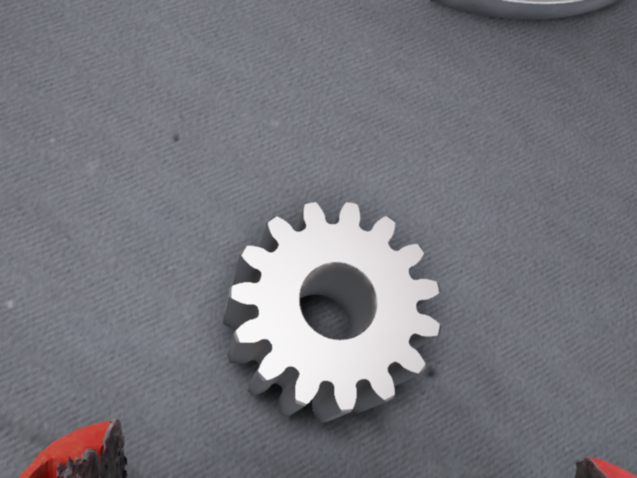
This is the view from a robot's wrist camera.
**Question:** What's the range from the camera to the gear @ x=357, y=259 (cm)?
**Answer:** 14.2 cm

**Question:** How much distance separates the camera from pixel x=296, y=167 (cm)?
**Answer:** 17.5 cm

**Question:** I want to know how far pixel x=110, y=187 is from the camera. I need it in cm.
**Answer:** 16.5 cm

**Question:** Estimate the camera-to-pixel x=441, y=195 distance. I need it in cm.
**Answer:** 17.9 cm

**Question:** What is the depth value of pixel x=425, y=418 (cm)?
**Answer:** 16.0 cm

